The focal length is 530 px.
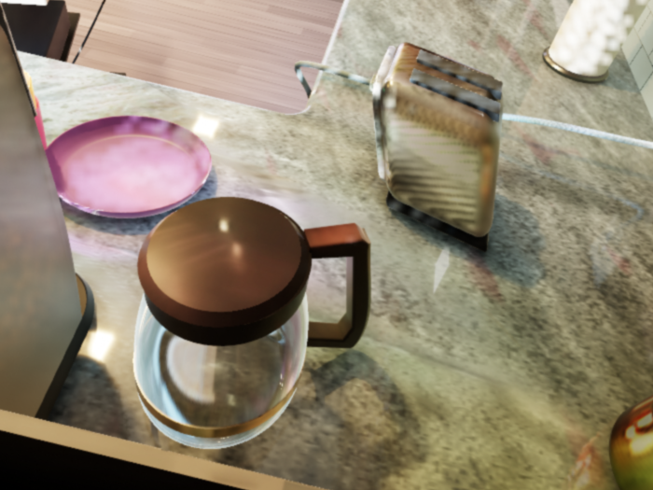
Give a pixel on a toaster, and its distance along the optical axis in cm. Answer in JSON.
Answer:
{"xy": [422, 173], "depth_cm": 64.9}

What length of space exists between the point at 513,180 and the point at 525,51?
0.434 meters

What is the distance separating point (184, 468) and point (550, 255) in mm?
630

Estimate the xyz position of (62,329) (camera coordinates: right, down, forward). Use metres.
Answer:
(-0.235, 0.075, 0.472)

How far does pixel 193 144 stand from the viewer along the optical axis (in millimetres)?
727

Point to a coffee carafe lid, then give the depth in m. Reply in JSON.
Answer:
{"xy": [196, 279], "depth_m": 0.375}

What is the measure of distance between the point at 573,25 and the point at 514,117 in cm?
30.6

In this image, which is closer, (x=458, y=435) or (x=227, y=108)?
(x=458, y=435)

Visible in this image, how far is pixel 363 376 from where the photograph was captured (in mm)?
554

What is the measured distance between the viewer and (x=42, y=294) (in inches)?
16.67

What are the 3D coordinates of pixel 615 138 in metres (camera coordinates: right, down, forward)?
(0.452, -0.167, 0.830)

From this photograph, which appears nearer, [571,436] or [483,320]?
[571,436]

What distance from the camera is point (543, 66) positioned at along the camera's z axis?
3.481 feet

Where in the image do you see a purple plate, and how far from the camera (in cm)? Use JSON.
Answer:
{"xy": [93, 166], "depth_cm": 68.5}

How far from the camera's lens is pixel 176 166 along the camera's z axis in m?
0.709

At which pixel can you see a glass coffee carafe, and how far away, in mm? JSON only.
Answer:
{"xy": [181, 395], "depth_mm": 413}

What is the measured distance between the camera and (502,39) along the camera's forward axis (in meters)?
1.112

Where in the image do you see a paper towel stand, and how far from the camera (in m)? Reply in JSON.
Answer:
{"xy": [600, 78], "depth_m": 1.045}

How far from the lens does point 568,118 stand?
94.8 centimetres

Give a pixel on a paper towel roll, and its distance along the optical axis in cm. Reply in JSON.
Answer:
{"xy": [612, 7], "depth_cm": 93.9}

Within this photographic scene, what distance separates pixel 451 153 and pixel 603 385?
0.308 metres

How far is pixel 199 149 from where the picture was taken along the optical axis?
2.367 ft

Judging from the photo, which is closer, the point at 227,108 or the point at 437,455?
the point at 437,455
